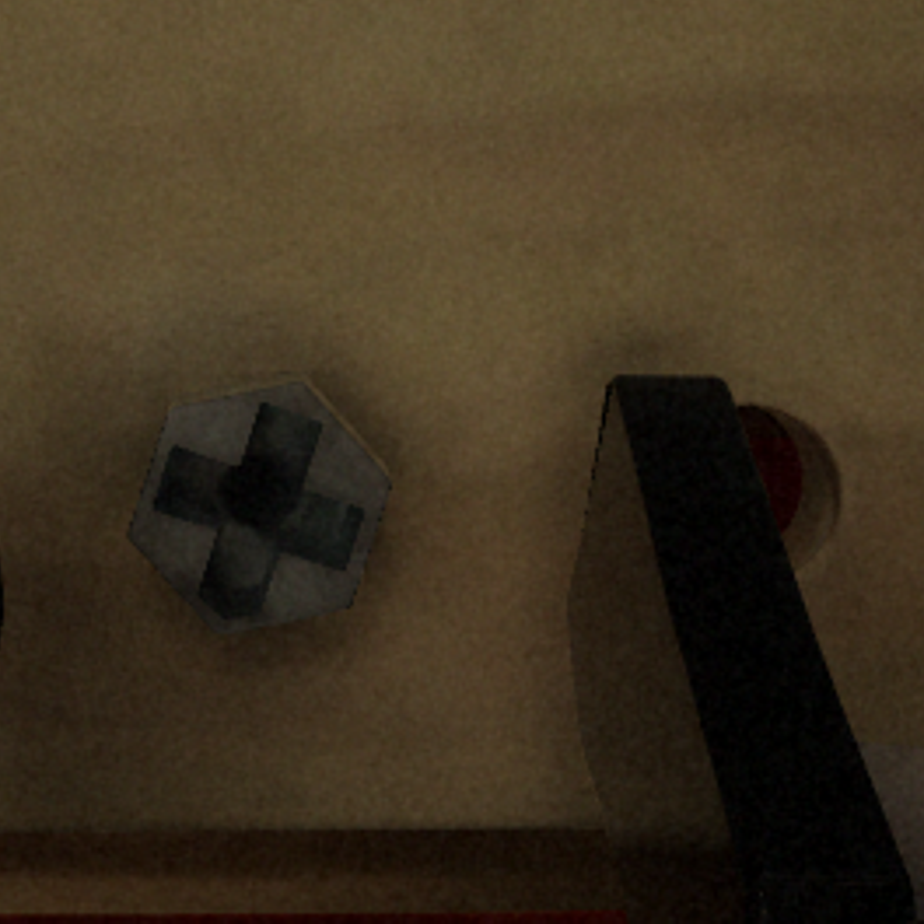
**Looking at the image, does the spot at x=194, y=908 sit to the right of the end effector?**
Nope

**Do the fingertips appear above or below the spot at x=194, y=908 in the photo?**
Above

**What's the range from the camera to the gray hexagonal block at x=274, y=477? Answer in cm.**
12 centimetres

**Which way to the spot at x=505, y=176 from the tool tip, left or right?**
Right

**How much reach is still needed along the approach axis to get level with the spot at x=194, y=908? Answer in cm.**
7 centimetres

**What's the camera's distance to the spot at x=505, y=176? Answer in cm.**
12 centimetres

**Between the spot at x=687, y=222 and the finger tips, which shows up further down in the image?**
The finger tips

